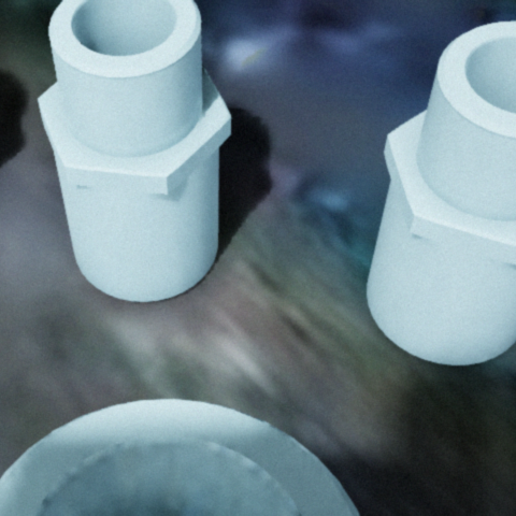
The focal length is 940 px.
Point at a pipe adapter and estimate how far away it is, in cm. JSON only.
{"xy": [131, 182], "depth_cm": 16.3}
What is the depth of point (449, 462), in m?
0.171
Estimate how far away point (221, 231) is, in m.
0.205
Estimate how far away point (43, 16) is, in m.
0.252
